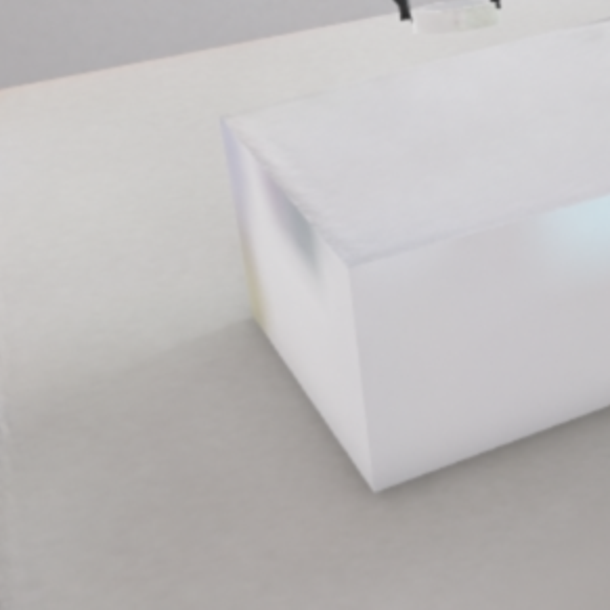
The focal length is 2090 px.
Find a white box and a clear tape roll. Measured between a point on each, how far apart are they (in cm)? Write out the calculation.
White box: at (571, 204), depth ≈ 107.2 cm
Clear tape roll: at (430, 13), depth ≈ 106.8 cm
Offset across the image ≈ 12.2 cm
Depth offset = 107.2 - 106.8 = 0.4 cm
Total distance = √(offset across the image² + depth offset²) = √(12.2² + 0.4²) = 12.2 cm
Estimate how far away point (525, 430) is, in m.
1.101
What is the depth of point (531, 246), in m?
1.067
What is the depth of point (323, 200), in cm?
110.5
